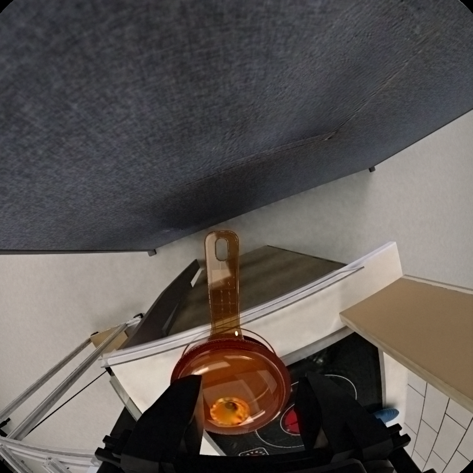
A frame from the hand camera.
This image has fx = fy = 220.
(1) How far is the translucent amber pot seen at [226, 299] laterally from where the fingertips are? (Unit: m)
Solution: Just about 0.013 m to the left.
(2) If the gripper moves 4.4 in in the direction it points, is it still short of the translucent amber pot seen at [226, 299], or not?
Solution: No
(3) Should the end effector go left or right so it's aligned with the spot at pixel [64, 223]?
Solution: Looks like left.
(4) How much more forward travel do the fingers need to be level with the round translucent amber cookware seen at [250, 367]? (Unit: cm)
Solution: 3.9 cm in the pointing direction.
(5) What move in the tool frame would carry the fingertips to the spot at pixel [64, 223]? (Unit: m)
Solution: The gripper should go 0.212 m to the left, 0.081 m up and 0.133 m forward.
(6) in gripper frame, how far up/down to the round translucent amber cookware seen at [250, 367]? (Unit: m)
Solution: It's 0.012 m down.
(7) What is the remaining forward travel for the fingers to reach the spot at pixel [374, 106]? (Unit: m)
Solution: Roughly 0.138 m.
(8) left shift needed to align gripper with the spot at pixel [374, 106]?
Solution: No
